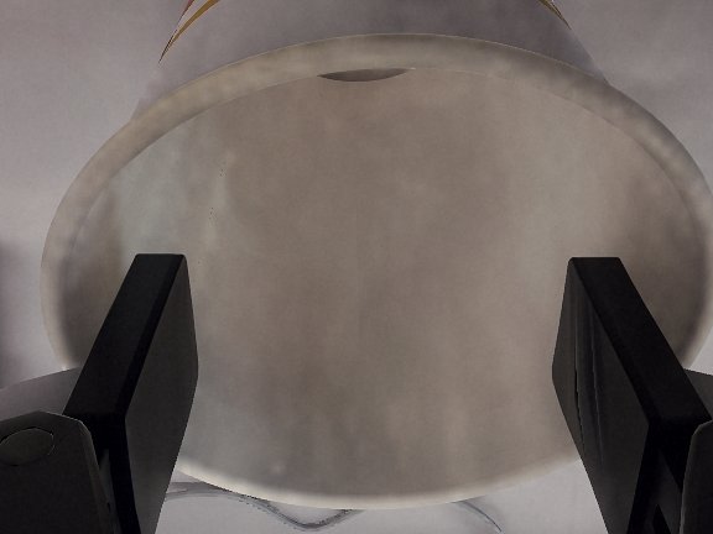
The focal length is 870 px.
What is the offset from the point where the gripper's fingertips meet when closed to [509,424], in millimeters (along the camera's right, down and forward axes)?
(23, 21, 17)

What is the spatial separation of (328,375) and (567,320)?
53 mm

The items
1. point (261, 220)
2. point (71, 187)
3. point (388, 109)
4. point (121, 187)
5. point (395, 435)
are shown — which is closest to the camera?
point (71, 187)

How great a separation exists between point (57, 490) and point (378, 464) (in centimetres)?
8.0

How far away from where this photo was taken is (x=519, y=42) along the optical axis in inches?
3.90

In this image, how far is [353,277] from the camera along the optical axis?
175 millimetres

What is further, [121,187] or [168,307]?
[121,187]

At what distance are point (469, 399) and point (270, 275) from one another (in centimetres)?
4.5

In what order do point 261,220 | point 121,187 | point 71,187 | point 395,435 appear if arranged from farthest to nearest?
point 261,220 > point 395,435 > point 121,187 > point 71,187

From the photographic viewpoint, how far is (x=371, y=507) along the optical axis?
0.479 ft

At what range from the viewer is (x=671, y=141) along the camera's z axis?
96 millimetres

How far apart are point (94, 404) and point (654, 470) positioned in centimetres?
5.9

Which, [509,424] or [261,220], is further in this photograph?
[261,220]

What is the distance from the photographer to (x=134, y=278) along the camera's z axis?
0.113 metres

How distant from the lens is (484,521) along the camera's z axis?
356mm

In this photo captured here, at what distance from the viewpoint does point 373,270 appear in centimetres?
17.7

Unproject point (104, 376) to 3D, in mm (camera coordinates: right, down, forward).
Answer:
(-27, 12, 95)

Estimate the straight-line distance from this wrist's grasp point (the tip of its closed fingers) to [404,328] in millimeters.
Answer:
38

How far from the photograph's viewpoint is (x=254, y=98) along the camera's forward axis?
19.4 cm

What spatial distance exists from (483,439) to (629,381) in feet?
0.179

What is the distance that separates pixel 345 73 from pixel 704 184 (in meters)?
0.126

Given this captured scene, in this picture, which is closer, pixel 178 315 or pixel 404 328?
pixel 178 315

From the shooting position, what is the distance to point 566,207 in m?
0.154

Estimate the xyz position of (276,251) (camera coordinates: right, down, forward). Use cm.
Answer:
(-1.6, -0.3, 17.3)

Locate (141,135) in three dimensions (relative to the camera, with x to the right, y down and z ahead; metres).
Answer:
(-0.023, -0.014, 0.092)

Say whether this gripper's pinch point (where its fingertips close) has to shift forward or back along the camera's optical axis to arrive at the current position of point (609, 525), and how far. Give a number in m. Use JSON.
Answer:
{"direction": "back", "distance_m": 0.026}

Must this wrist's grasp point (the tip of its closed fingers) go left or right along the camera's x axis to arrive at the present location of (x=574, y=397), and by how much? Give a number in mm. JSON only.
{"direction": "right", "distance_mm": 26}
